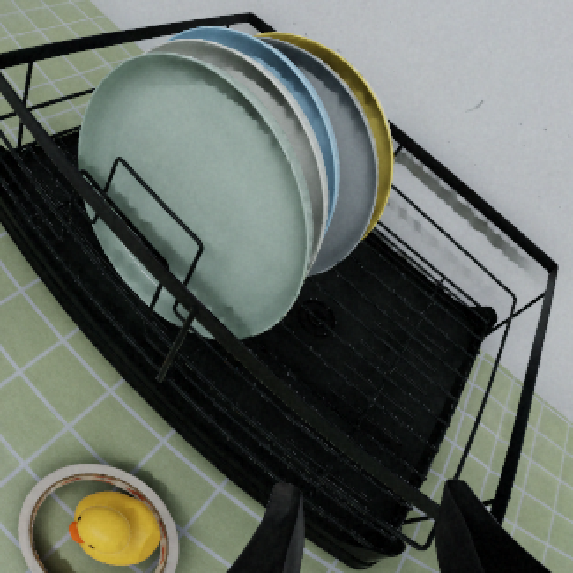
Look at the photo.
In this image, the depth of the white tape roll at column 143, row 496 is roughly 26.7 cm.
Seen from the camera, the black dish rack at column 148, row 254 lies at a depth of 22.9 cm.
The vector from the yellow rubber duck at column 108, row 538 to the white tape roll at column 143, row 496 has a length of 4.4 cm.
Between the yellow rubber duck at column 108, row 538 and the spot at pixel column 476, row 69, the greater distance from the camera belongs to the spot at pixel column 476, row 69.
The spot at pixel column 510, row 376 sits deeper in the scene than the spot at pixel column 111, row 453, by 19.7 cm.
The distance between the lens and the spot at pixel column 445, row 41 is 38.2 cm.
From the look of it, the spot at pixel column 565, row 559 is 36.8 cm from the camera.
The camera sees the spot at pixel column 78, row 120 at a depth of 42.3 cm.
